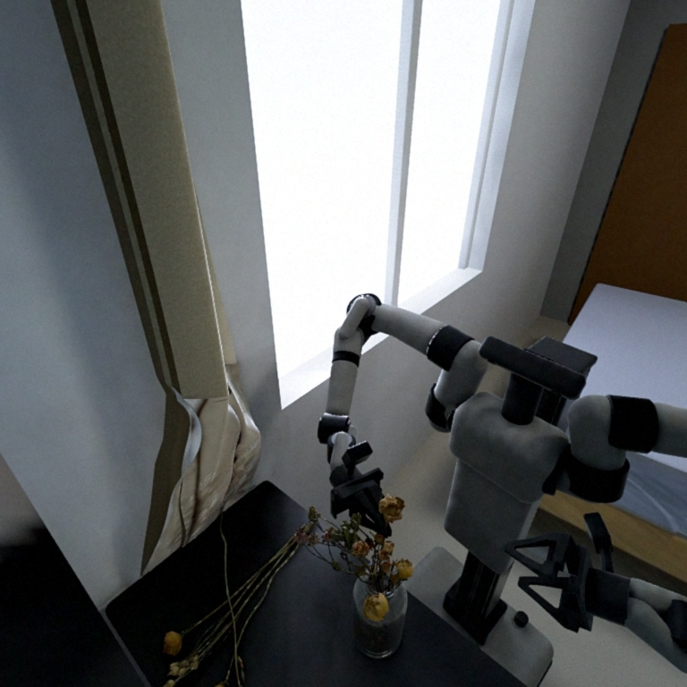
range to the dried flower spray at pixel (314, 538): 22.9 inches
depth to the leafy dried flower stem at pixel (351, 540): 23.4 inches
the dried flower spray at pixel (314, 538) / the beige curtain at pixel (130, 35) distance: 27.1 inches
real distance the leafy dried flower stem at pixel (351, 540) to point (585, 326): 75.0 inches
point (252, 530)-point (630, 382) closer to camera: Point (252, 530)
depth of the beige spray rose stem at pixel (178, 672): 29.1 inches
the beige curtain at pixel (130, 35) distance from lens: 18.7 inches
